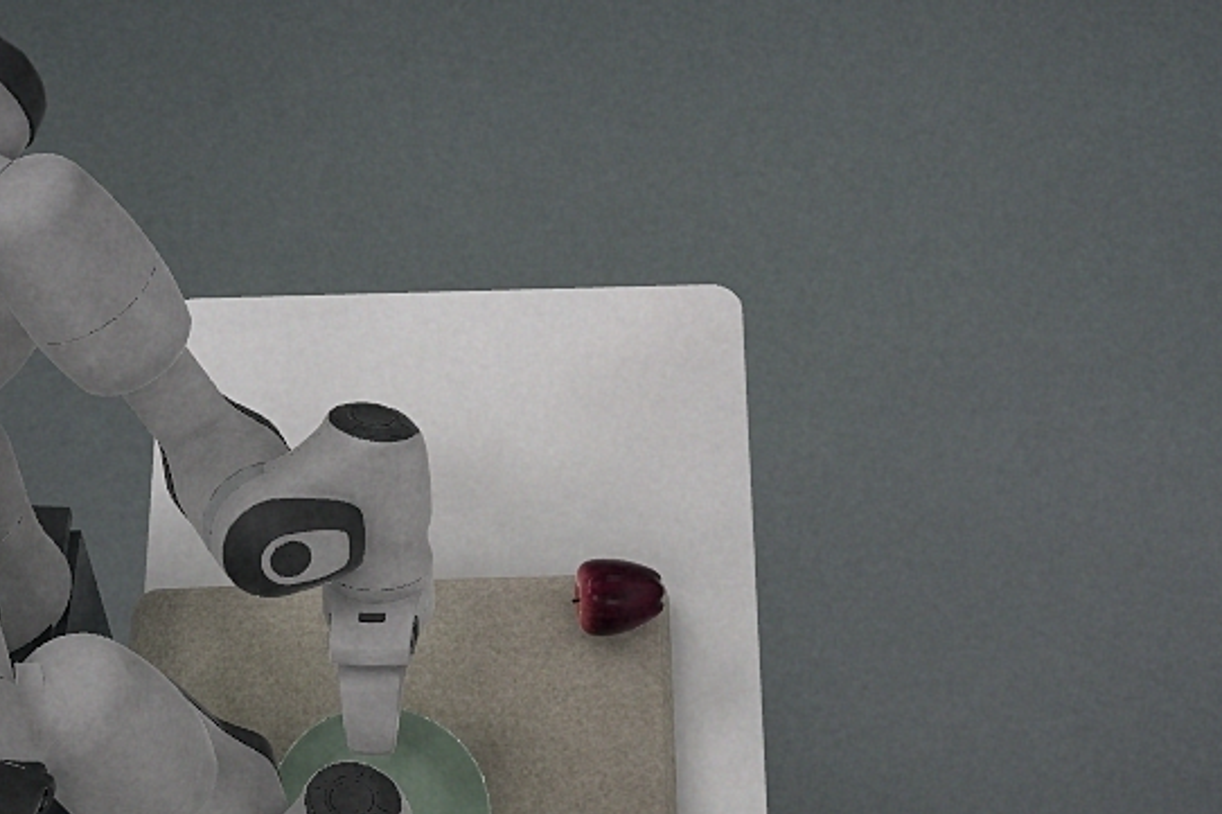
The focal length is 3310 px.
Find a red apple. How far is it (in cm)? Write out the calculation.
Pixel: (598, 587)
Opposite edges: (574, 598), (662, 598)
Apparent span = 662 - 574 = 88 px
Physical span: about 7.6 cm
Distance = focal length * physical span / apparent span = 3310 * 7.6 / 88 = 285.9 cm
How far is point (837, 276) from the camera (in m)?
4.009
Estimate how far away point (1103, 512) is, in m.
3.821
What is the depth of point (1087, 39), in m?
4.202
